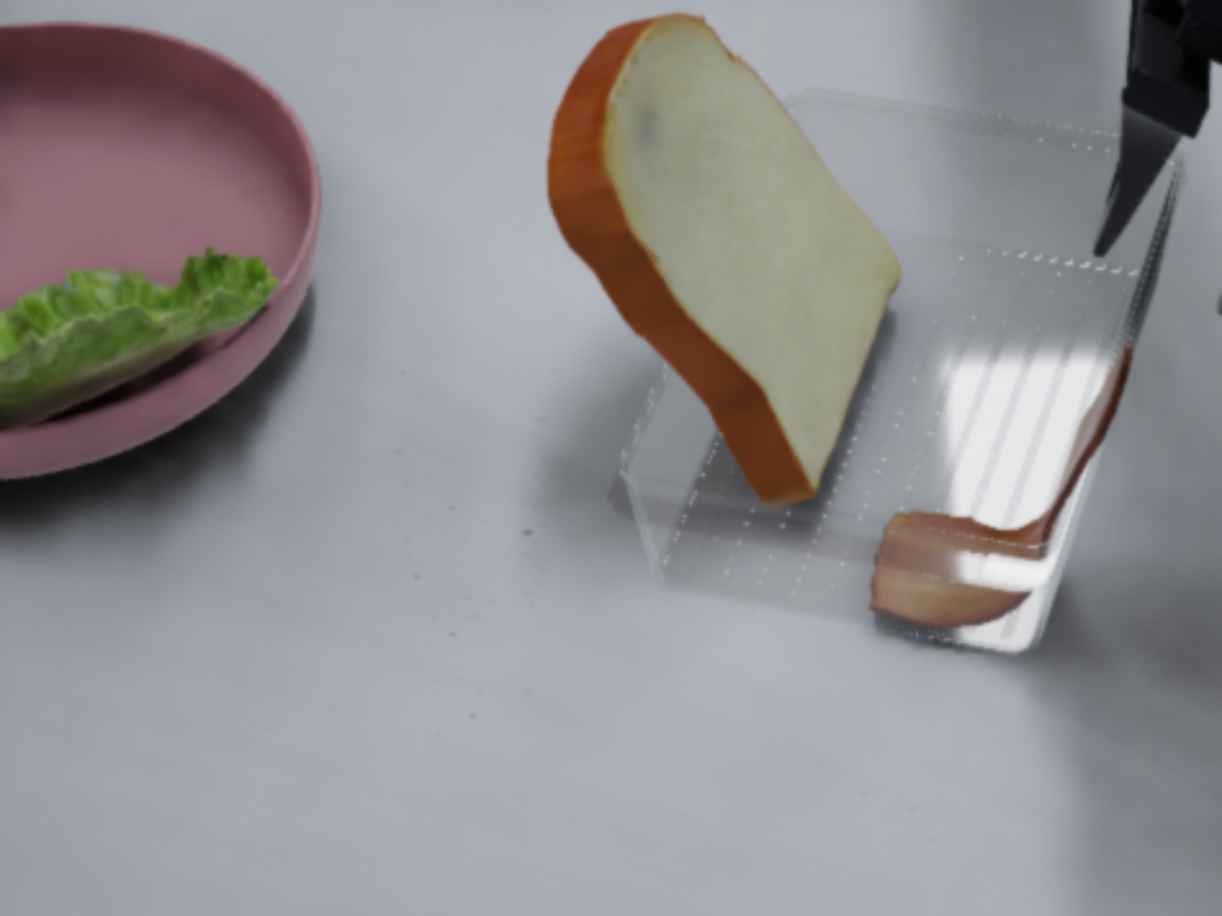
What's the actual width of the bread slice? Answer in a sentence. For the bread slice, the width is 5.3 inches.
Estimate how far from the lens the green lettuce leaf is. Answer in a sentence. The green lettuce leaf appears at a camera distance of 41.9 inches.
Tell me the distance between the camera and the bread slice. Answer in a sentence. The picture puts the bread slice at a depth of 41.9 inches.
